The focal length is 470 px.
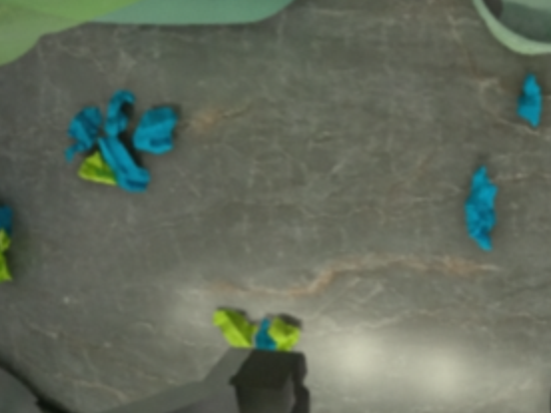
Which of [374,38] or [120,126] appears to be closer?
[374,38]

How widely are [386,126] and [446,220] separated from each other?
2.37 inches

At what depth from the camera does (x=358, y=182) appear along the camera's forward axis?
0.246m

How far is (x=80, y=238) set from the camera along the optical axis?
304 mm

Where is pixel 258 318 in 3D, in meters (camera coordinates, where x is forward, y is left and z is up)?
(0.277, 0.012, -0.067)

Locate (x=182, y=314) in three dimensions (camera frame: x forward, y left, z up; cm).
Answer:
(29.1, 6.1, -6.8)

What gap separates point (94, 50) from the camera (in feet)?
0.911

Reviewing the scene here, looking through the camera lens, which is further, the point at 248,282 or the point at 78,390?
the point at 78,390

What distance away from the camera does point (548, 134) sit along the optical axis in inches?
8.41

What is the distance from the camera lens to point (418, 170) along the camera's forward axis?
0.236 metres

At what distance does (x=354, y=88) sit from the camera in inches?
9.36

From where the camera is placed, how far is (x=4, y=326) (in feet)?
1.140

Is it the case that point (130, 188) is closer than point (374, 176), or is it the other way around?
point (374, 176)

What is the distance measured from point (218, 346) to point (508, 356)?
17.8 cm

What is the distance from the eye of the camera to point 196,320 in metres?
0.289

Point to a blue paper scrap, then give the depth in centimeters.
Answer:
[486,220], 22.3 centimeters

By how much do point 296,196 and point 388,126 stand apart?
2.48 inches

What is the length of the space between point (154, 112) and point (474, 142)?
0.181m
